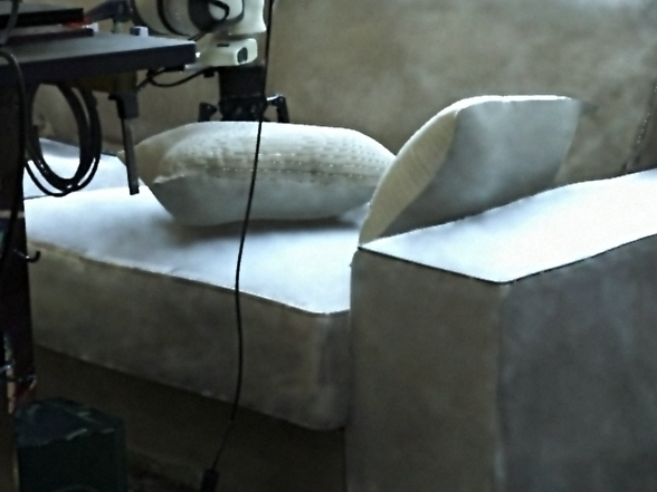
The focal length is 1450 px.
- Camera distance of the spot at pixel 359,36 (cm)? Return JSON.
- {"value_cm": 264}
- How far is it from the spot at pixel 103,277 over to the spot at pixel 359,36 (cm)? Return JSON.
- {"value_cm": 76}
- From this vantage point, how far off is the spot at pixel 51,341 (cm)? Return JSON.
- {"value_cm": 225}
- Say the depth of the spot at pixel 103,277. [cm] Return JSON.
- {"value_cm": 213}
